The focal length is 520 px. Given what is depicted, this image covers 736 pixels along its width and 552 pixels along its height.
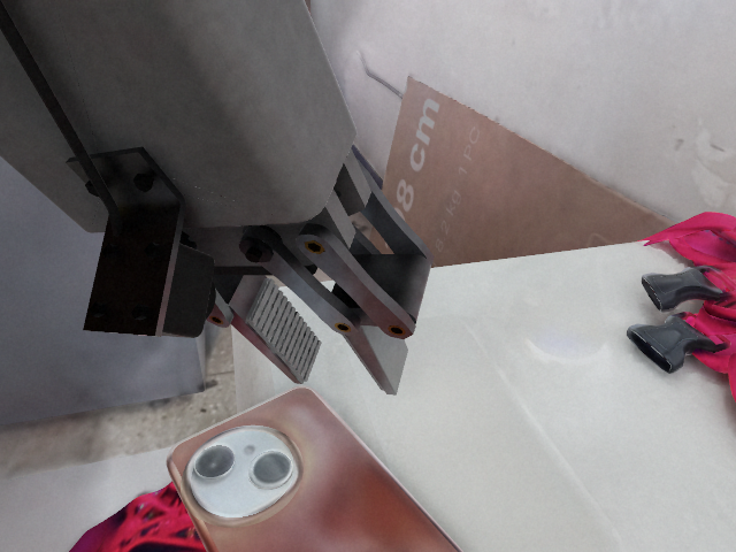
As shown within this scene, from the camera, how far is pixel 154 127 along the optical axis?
11.9cm

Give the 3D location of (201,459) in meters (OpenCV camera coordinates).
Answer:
(-0.075, 0.082, 0.235)

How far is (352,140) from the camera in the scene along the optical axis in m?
0.147

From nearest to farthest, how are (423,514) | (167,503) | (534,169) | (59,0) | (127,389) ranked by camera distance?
(59,0), (423,514), (167,503), (534,169), (127,389)

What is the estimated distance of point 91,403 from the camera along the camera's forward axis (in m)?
1.244

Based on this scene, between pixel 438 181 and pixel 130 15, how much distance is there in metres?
1.448

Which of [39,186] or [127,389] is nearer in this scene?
[39,186]

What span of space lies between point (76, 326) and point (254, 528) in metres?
1.091

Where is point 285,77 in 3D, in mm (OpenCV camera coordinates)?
(-18, -44, 117)

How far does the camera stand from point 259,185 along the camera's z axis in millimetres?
126

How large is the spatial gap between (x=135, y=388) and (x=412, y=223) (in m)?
0.917

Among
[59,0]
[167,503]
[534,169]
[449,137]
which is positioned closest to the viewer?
[59,0]

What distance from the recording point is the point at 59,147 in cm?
13.5

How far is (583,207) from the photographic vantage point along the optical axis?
0.981 meters

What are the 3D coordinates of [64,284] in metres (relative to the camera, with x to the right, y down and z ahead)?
(-0.626, 0.018, 1.072)

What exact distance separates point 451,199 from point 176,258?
134.7 centimetres

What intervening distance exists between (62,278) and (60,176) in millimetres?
1065

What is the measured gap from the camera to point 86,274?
42.23 inches

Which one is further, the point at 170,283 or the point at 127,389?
the point at 127,389

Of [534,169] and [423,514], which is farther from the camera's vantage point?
[534,169]

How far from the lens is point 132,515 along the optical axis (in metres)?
0.983

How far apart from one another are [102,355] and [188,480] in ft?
3.603

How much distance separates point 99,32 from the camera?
101mm
